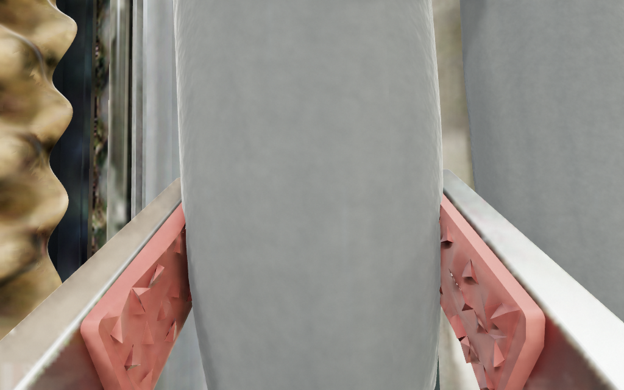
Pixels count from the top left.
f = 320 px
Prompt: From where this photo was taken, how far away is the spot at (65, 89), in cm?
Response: 19.0 cm

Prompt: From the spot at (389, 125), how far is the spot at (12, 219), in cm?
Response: 18.6 cm

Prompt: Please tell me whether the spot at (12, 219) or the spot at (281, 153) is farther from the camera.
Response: the spot at (12, 219)

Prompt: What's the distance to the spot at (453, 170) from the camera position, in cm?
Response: 16.1 cm

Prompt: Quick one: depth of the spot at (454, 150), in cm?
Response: 16.1 cm

